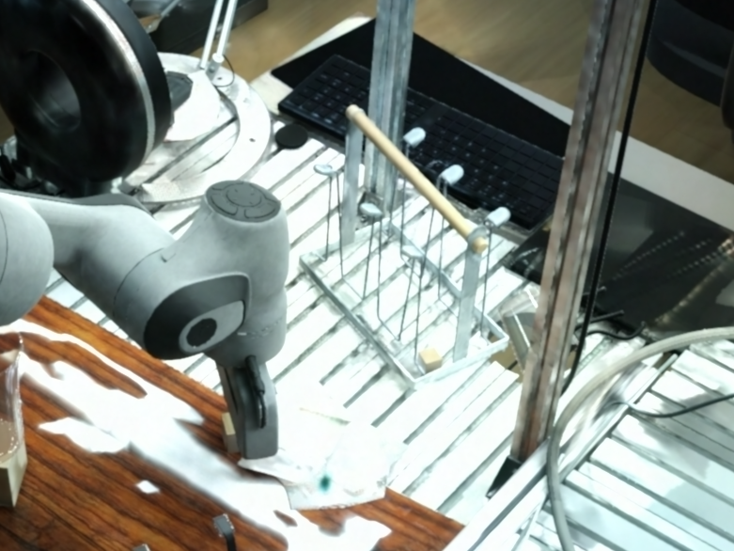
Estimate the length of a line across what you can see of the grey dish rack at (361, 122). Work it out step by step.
Actual span ≈ 26.4 cm
Edge pixels: (343, 172), (504, 348)
Apparent span = √((504 − 343)² + (348 − 172)²) = 239 px
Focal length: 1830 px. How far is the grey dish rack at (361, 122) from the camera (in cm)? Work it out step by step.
Distance from the camera = focal length × actual span ÷ apparent span = 1830 × 26.4 ÷ 239 = 202.1 cm
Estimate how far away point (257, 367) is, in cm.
172.3
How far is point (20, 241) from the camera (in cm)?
142.6
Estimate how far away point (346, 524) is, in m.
1.812
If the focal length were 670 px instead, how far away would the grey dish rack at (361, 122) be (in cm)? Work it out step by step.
Distance from the camera = focal length × actual span ÷ apparent span = 670 × 26.4 ÷ 239 = 74.0 cm
